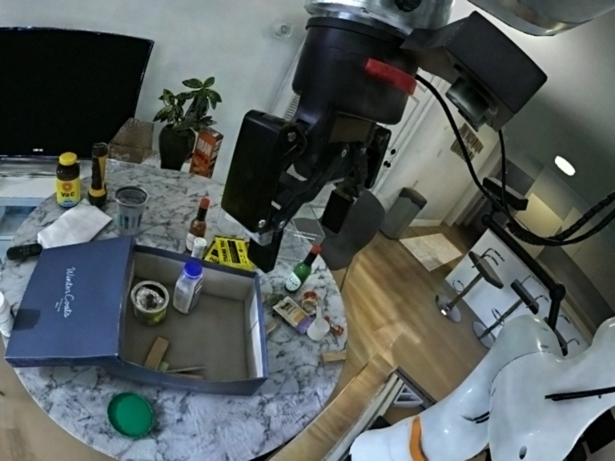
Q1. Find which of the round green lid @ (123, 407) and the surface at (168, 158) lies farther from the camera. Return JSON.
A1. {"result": "surface at (168, 158)"}

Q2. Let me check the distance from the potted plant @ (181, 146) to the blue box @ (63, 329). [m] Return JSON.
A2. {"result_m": 0.931}

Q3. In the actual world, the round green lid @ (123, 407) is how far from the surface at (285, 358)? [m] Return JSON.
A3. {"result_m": 0.393}

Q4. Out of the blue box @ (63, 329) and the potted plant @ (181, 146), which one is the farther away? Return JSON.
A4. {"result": "potted plant"}

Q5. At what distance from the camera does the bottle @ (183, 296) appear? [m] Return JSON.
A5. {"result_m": 0.533}

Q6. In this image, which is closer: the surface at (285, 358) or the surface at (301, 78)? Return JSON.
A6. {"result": "surface at (301, 78)"}

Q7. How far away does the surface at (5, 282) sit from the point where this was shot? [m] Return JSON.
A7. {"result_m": 0.336}

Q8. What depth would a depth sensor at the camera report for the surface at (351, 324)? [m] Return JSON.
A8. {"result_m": 1.883}

